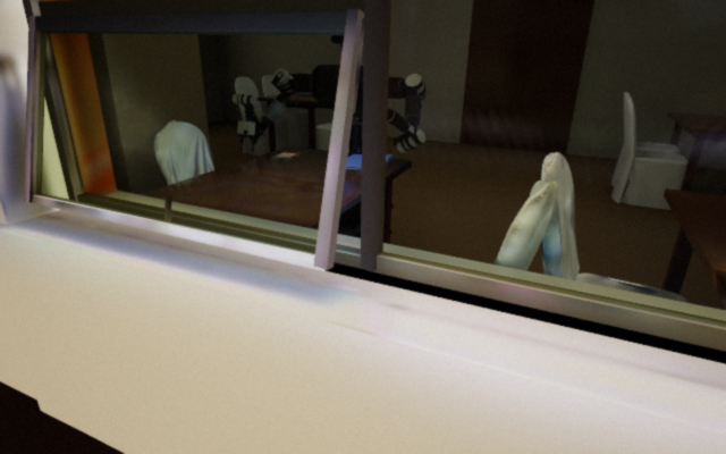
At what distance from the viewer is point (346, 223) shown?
3046mm

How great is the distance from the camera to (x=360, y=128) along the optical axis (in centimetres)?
301.1

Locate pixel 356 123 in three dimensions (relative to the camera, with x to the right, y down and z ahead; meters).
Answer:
(-0.041, -0.682, 2.954)

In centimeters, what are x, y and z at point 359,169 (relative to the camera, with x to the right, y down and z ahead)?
(-2.0, -29.2, 228.9)

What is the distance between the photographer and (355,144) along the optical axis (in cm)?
308.4

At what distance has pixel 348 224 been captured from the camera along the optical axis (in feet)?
9.978

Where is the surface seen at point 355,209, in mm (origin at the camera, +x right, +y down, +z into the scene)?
(-50, -119, 3042)

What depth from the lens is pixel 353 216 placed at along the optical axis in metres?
2.919

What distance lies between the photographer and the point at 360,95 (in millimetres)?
2652

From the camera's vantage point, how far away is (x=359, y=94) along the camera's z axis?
2653 mm

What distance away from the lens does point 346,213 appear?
2956 mm

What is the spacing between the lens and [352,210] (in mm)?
3019
